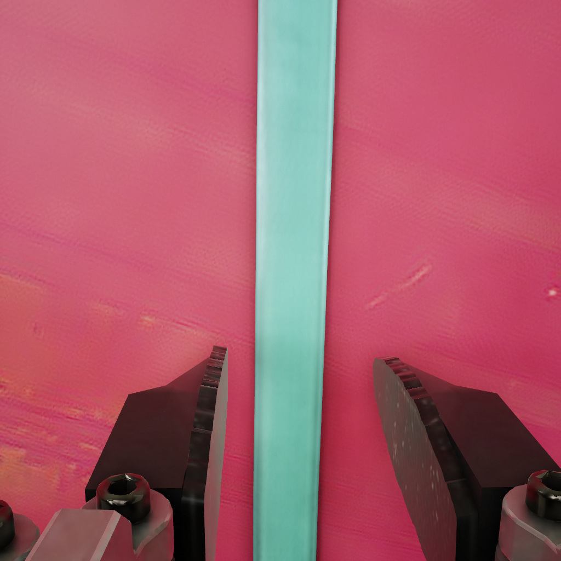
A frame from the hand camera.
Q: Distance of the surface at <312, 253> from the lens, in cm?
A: 14.4
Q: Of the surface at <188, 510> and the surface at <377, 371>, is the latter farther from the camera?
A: yes
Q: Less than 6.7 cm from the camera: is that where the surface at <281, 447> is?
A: no
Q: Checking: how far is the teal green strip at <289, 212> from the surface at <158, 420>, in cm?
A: 6.4
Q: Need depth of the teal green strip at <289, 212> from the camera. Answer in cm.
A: 14.1
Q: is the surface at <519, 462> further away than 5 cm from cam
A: yes
